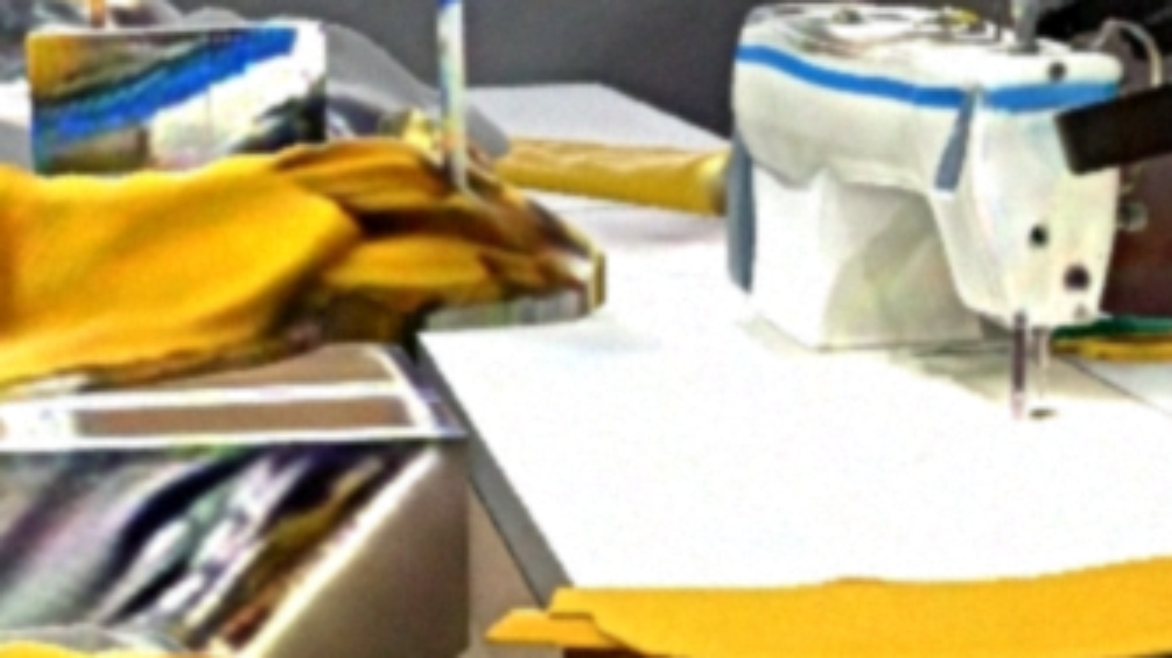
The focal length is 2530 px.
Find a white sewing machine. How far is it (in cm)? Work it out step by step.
Pixel: (886, 197)
Endpoints: (890, 346), (960, 11)
Size in pixels = sqrt((960 - 890)^2 + (346 - 11)^2) = 342 px
Real size ≈ 23.7 cm
Distance = focal length * real size / size in pixels = 2530 * 23.7 / 342 = 175.3 cm
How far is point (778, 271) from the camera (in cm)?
185.3
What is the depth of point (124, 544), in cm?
156.3
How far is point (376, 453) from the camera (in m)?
1.580
